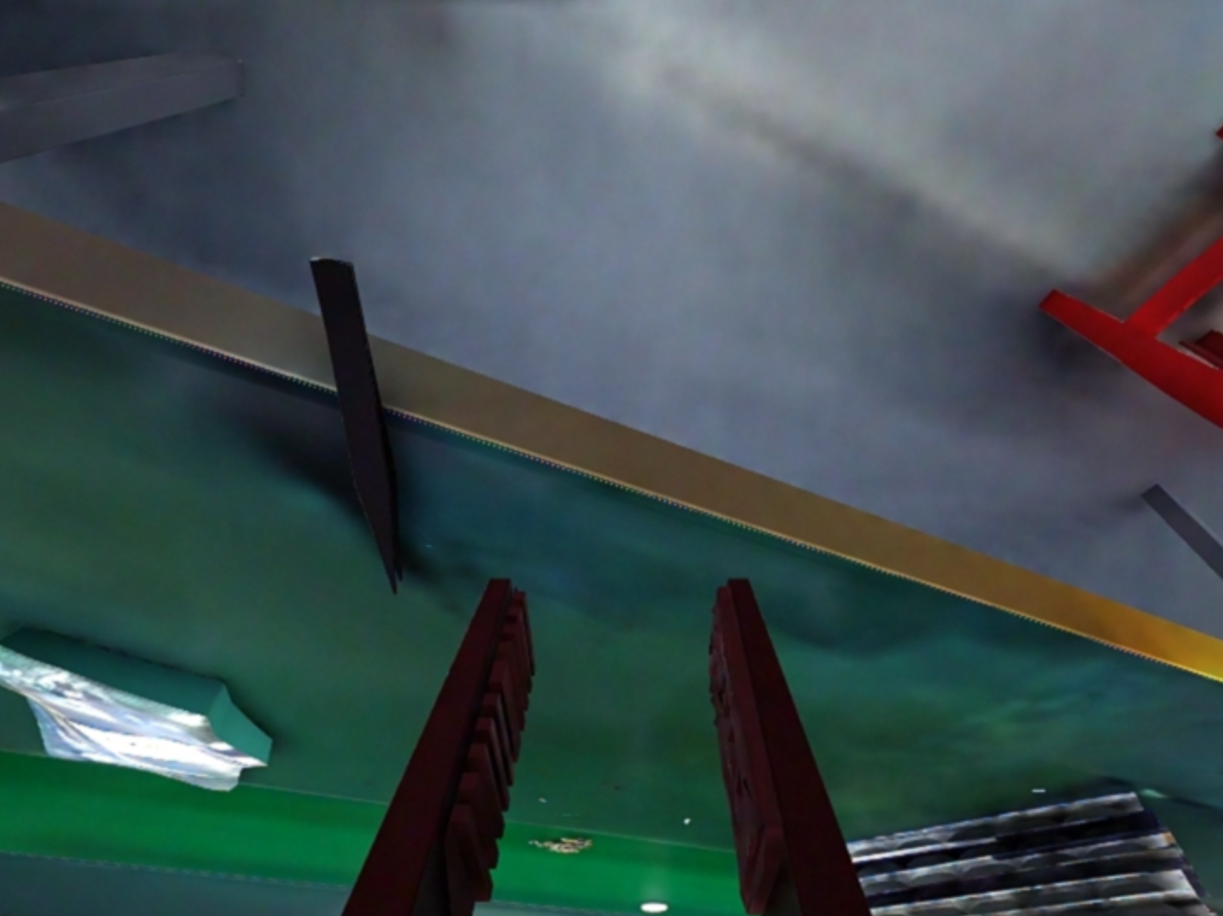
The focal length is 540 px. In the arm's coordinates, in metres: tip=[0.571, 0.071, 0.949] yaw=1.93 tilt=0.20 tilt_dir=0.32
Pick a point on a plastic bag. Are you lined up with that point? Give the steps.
Plastic bag: pixel (80, 720)
Going straight down, the gripper lands at: (638, 77)
Gap right in the picture ≈ -0.273 m
Gap up in the picture ≈ -0.178 m
Picture right, in the arm's axes = (cos(yaw), sin(yaw)) = (cos(1.93), sin(1.93)) = (-0.352, 0.936)
Picture up, in the arm's axes = (-sin(yaw), cos(yaw)) = (-0.936, -0.352)
Move = gap right × picture right + gap up × picture up = -0.273 × (-0.352, 0.936) + (-0.178) × (-0.936, -0.352) = (0.263, -0.193) m
Target = tip + move = (0.571, 0.071) + (0.263, -0.193) = (0.834, -0.122) m
Length of the move = √(0.263² + (-0.193)²) = 0.326 m
Lined up (within 0.02 m)? 0.326 ≥ 0.02, so no
